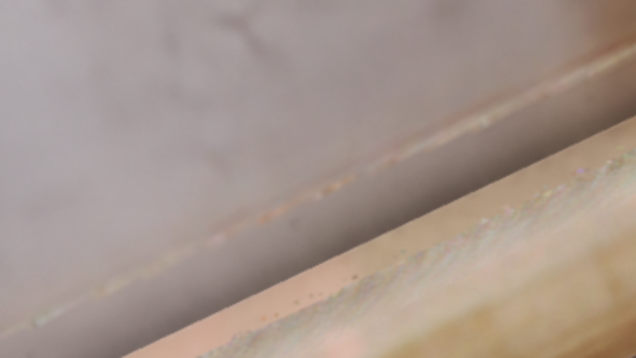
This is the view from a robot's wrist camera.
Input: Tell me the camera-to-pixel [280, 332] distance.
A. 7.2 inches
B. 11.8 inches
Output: B.
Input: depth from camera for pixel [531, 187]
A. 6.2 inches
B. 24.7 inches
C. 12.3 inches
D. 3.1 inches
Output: C.
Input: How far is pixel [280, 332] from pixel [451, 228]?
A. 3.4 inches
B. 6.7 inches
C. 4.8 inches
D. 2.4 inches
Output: D.
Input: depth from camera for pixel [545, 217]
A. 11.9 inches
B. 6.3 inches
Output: A.
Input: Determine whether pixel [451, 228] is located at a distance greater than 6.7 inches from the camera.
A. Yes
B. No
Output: A.
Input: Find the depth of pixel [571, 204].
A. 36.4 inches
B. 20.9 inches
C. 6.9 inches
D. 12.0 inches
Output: D.
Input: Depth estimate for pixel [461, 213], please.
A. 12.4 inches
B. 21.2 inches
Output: A.
